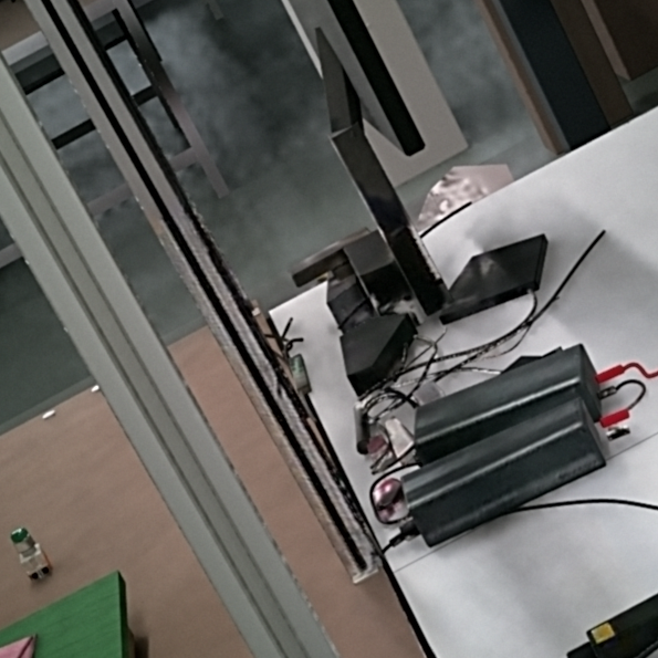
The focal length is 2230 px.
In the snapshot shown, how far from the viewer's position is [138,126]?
7.862 ft

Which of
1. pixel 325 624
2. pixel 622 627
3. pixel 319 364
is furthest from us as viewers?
pixel 319 364

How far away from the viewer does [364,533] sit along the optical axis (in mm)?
2567

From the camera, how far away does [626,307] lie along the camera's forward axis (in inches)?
115.28

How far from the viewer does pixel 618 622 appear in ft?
7.047

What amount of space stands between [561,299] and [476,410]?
0.416 m

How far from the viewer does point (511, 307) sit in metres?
3.128

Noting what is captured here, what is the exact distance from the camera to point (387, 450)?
9.349 ft

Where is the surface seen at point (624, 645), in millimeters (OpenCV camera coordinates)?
(282, 302, 2132)

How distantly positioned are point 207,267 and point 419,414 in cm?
44.4

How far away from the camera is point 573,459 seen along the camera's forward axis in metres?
2.529

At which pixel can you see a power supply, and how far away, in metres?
(478, 481), 2.535 metres

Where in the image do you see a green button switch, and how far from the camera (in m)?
(32,553), 3.052 m

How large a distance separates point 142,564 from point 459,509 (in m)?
0.558

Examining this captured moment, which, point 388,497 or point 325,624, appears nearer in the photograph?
point 325,624

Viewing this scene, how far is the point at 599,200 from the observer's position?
11.002 ft

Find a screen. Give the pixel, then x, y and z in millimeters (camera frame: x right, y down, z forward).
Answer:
(330, 14), at (1, -415, 2943)

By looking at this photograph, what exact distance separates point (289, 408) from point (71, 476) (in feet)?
3.070

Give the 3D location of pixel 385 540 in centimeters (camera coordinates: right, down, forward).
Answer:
(6.7, 25.0, 264.3)

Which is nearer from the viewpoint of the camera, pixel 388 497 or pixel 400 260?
pixel 388 497
